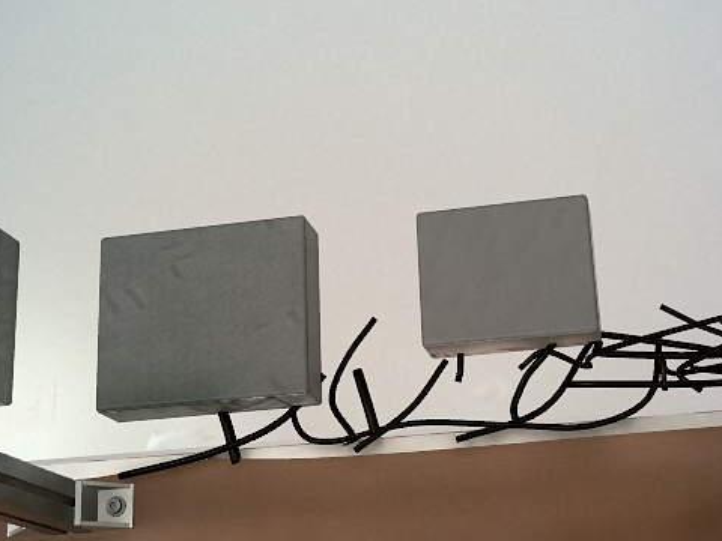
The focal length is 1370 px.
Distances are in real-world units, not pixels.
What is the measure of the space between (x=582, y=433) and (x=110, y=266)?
43.6 cm

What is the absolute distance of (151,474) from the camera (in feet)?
3.902

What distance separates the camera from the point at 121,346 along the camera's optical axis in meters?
1.190

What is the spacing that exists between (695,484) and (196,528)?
41.6cm

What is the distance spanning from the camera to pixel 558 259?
3.702 feet

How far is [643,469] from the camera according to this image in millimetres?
1094

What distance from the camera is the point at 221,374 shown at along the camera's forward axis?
116.1cm

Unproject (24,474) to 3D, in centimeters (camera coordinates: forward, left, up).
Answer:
(107.2, 26.2, -15.9)

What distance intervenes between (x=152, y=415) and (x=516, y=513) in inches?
12.89

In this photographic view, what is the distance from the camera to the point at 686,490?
3.547 ft

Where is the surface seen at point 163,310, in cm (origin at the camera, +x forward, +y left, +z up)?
(119.1, 17.2, -3.5)

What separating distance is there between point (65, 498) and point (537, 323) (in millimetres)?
420

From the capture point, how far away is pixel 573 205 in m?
1.140

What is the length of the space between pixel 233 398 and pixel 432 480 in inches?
7.06

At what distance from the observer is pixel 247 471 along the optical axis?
3.839ft

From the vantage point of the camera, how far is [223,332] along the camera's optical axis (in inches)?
46.14

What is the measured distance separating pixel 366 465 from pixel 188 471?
0.157m

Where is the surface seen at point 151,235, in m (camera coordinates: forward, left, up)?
(1.216, 0.186, 0.031)
